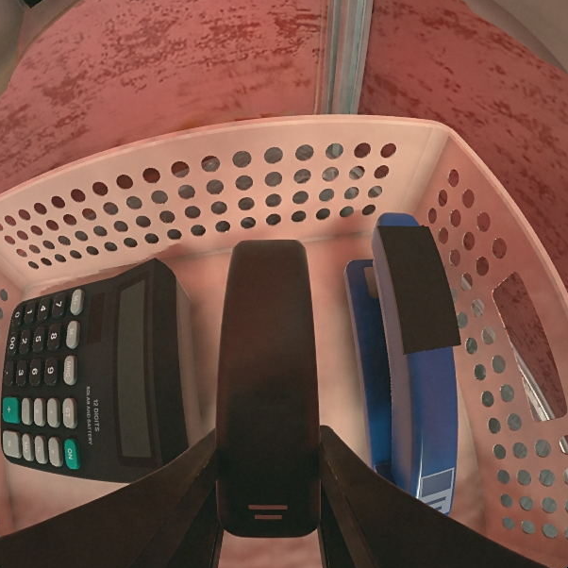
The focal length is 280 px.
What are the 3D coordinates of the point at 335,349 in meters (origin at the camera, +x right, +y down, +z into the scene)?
(0.029, 0.036, 0.151)

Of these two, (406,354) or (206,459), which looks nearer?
(206,459)

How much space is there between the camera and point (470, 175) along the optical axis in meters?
0.116

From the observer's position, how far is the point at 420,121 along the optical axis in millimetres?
125

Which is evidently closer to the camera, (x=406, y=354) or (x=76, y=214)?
(x=406, y=354)

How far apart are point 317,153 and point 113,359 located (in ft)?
0.490

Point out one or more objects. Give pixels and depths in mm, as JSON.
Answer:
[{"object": "black calculator", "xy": [115, 386], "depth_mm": 113}, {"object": "blue stapler", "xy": [412, 392], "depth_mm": 93}, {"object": "black stapler", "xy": [273, 490], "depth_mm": 59}]

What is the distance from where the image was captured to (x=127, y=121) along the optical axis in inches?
7.22

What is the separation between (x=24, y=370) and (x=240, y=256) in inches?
6.22

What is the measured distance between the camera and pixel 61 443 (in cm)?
9.8

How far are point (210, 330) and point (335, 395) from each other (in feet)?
0.257

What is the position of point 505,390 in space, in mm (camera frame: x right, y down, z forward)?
(144, 70, 134)

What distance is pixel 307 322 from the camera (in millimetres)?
82

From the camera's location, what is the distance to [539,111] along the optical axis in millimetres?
100

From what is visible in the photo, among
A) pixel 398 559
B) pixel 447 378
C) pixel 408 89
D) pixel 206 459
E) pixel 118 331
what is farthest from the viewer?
pixel 408 89

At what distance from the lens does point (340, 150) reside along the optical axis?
31.2 cm

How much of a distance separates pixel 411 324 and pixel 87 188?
17.4 cm

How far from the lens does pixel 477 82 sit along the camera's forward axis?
129mm
